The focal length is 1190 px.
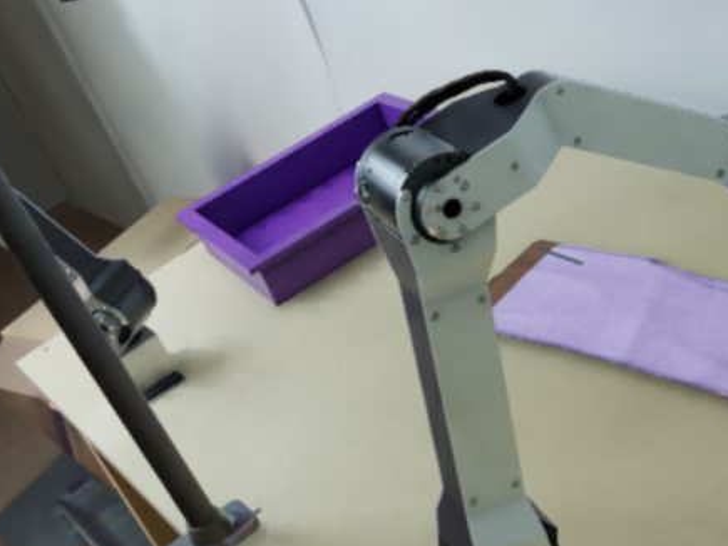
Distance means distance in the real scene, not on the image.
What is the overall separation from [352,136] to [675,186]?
1.715ft

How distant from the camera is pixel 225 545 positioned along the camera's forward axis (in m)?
1.05

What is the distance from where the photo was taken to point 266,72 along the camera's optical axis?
2402 mm

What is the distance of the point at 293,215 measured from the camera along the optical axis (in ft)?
5.29

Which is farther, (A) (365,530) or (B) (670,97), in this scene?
(B) (670,97)

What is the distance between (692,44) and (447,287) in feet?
2.78

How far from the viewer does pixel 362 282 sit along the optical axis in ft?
4.55

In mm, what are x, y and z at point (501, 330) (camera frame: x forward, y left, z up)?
(1170, -136, -57)

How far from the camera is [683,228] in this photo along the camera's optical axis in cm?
121.6

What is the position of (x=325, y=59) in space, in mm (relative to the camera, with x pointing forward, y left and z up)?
(2164, 69, 385)

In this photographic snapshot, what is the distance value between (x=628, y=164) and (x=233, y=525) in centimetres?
63.2

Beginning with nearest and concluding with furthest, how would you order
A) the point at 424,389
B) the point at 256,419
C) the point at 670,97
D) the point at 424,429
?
1. the point at 424,389
2. the point at 424,429
3. the point at 256,419
4. the point at 670,97

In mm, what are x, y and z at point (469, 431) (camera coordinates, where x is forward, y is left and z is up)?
(704, -63, -94)

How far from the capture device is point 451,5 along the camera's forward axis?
1.74 metres

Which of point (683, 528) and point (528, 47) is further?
point (528, 47)

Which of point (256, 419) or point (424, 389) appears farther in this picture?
point (256, 419)

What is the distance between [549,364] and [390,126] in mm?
653

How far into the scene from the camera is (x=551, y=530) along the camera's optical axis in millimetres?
739

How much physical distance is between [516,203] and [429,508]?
507 mm

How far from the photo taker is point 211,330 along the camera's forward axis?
142.9 centimetres

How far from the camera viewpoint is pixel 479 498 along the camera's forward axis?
2.375 ft

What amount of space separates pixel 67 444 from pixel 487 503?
189.2cm

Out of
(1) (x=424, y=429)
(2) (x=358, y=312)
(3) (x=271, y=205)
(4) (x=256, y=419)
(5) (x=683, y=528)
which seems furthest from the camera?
(3) (x=271, y=205)
